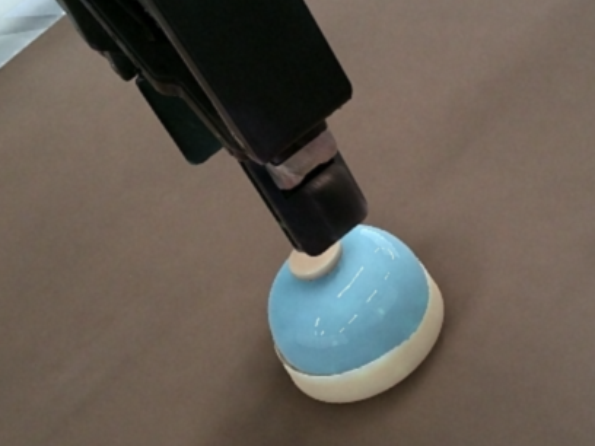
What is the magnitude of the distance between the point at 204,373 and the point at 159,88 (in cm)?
16.7

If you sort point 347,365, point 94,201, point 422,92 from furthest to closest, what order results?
point 94,201 > point 422,92 > point 347,365

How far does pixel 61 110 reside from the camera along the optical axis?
654 millimetres

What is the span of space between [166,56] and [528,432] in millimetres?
153

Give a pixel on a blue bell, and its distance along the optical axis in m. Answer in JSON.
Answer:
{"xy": [376, 319], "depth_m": 0.273}

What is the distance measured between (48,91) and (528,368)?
55.0 centimetres

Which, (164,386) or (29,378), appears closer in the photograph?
(164,386)

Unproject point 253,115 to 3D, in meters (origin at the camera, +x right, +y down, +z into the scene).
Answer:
(-0.009, -0.023, 0.172)

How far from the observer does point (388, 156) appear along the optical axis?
0.389m

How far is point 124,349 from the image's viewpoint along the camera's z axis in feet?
1.243

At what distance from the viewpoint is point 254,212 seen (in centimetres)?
41.0

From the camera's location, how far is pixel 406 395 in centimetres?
28.0

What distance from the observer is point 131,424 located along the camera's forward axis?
13.32 inches

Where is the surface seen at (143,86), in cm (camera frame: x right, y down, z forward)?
(-5.2, -4.7, 28.0)

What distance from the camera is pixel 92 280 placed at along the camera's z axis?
43.7cm

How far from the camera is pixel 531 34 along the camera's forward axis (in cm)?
40.8

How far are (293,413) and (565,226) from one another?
0.122 metres
